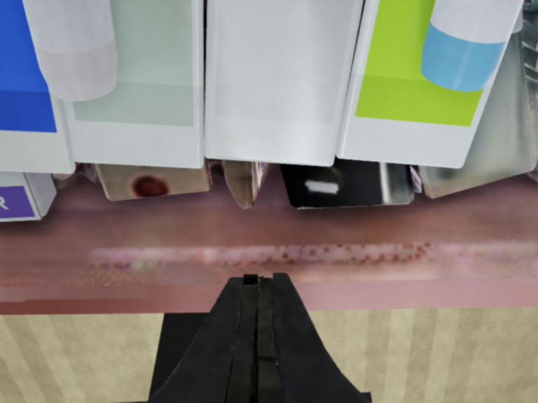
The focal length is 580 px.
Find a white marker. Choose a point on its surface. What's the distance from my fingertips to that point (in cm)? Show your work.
Where the fingertips would meet: pixel (259, 301), depth ≈ 10.8 cm
White marker: pixel (76, 52), depth ≈ 8.8 cm
Forward = object depth − fingertip depth = 8.8 − 10.8 = -2.0 cm
Right of the fingertips ≈ -2.7 cm
Down from the fingertips ≈ -4.1 cm
Straight-line distance = √(forward² + right² + down²) = √((-2.0)² + (-2.7)² + (-4.1)²) = 5.3 cm
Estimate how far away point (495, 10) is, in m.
0.084
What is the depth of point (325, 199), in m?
0.127
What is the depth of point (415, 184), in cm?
13.2
